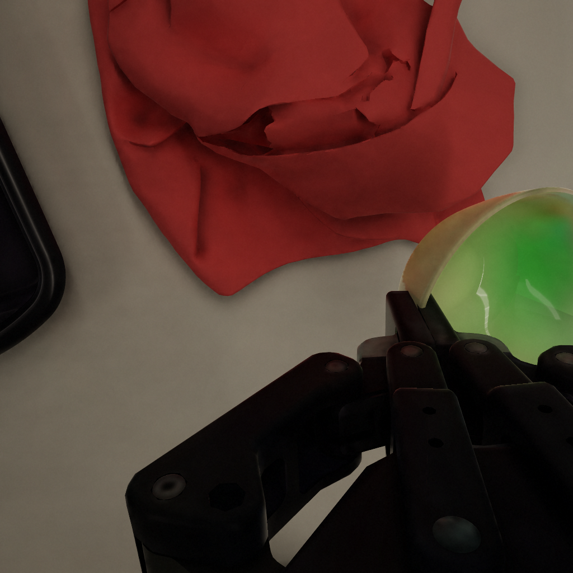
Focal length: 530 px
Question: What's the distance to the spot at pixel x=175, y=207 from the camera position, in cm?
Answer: It's 27.3cm away.

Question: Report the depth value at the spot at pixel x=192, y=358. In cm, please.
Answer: Roughly 32.8cm.

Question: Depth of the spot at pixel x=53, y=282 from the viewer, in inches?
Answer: Close to 10.9in.

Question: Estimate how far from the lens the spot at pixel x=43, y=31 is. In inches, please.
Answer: 10.8in from the camera.

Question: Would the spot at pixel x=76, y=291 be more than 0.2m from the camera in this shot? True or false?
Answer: True

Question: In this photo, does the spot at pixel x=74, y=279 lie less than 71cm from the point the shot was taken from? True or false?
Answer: True

